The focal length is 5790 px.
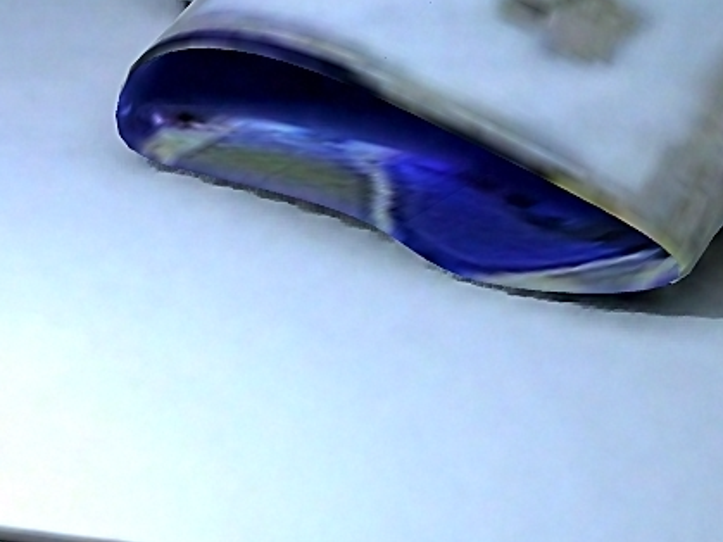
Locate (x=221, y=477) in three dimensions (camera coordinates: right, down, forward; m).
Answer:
(-0.013, 0.019, 0.544)

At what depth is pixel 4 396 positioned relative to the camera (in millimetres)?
564

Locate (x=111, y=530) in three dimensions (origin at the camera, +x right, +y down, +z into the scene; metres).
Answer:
(-0.023, 0.024, 0.534)

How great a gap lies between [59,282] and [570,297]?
53mm

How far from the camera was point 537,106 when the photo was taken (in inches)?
22.70

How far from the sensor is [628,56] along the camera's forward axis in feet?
1.904

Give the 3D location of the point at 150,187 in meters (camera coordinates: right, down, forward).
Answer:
(-0.022, -0.009, 0.614)

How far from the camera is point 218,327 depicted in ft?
1.895

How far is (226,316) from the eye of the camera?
0.580 meters

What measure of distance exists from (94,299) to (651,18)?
63mm

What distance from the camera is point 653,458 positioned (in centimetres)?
54.2

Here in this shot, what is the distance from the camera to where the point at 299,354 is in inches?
22.44

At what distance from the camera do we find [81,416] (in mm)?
559

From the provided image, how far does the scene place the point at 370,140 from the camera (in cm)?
61.6
